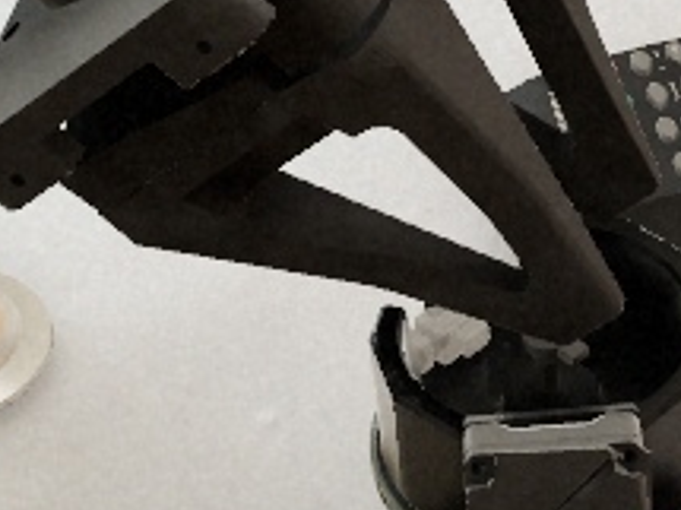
Input: I want to know how far the spot at pixel 207,80 is from the camera. Give it in millimetres. Spell it out.
Output: Six hundred fifty-five millimetres
Input: How far away does the spot at pixel 330,166 sit from the point where this was shot, in millimetres? Spell it out.
Output: Eight hundred ninety-two millimetres
Input: depth check: the spot at pixel 296,289 beyond the spot at pixel 479,99? Write 1 for yes and 0 for no.
Output: 1
Input: distance the spot at pixel 330,166 and the spot at pixel 207,80
Give it in millimetres. Spell it out.
Output: Two hundred thirty-eight millimetres
